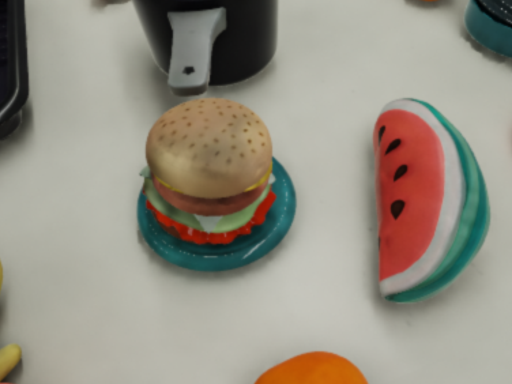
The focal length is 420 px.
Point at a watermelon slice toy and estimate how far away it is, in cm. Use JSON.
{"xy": [418, 138], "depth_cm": 24.4}
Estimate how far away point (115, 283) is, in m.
0.237
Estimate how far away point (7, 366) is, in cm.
19.7
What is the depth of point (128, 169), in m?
0.289
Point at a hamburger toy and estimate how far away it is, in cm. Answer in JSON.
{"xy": [195, 165], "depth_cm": 20.2}
